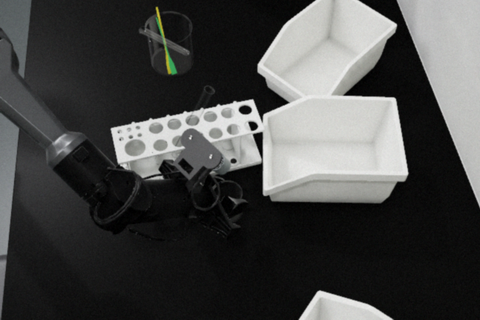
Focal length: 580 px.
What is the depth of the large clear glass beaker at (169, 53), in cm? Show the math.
Actual span ≈ 12.1 cm
Edges: (168, 11), (171, 76)
Apparent span = √((171 - 168)² + (76 - 11)²) = 65 px
Depth = focal length · actual span / apparent span = 580 · 12.1 / 65 = 108.0 cm
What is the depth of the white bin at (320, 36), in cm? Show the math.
Actual span ≈ 18.6 cm
Edges: (284, 24), (363, 76)
Apparent span = √((363 - 284)² + (76 - 24)²) = 95 px
Depth = focal length · actual span / apparent span = 580 · 18.6 / 95 = 113.6 cm
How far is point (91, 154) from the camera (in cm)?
70.2
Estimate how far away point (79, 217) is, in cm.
94.8
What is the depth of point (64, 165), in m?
0.690
